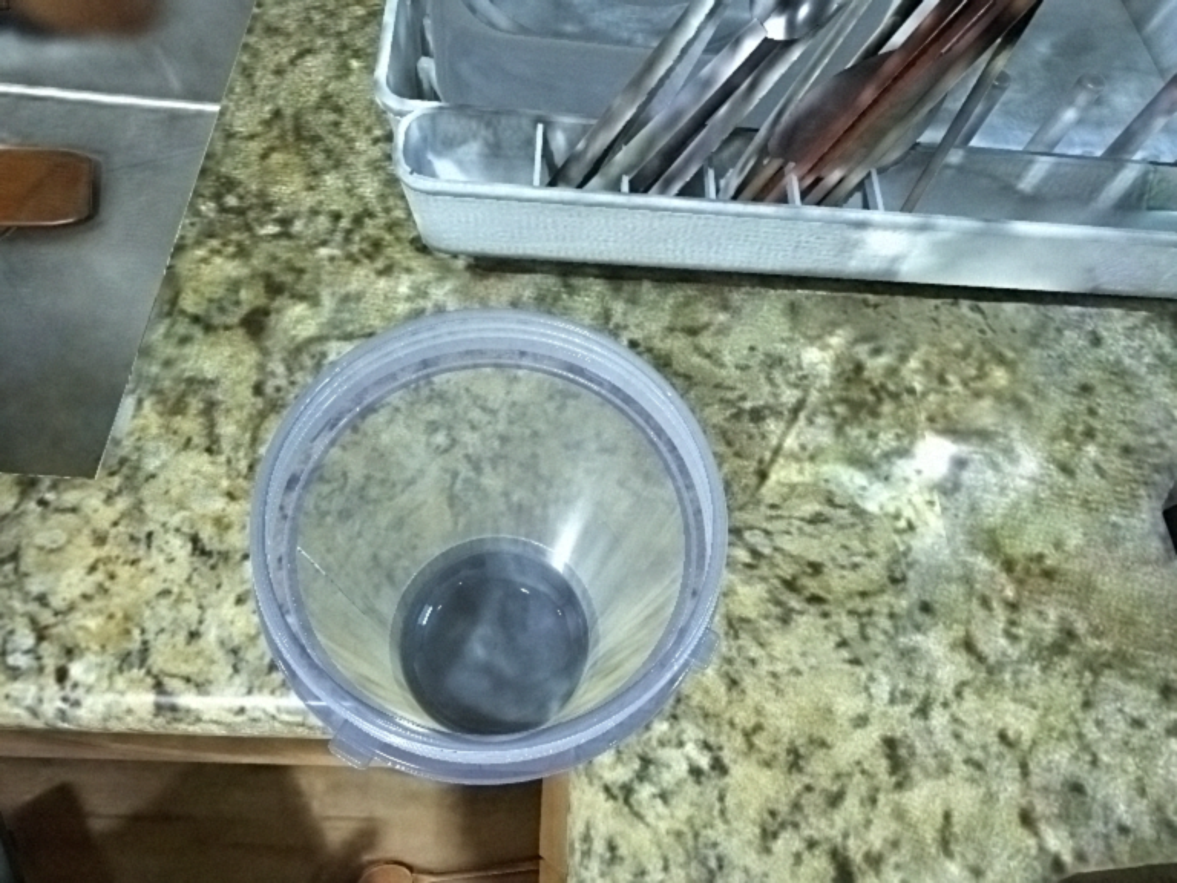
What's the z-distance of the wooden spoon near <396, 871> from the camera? 0.981 m
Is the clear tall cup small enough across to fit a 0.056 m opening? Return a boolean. False
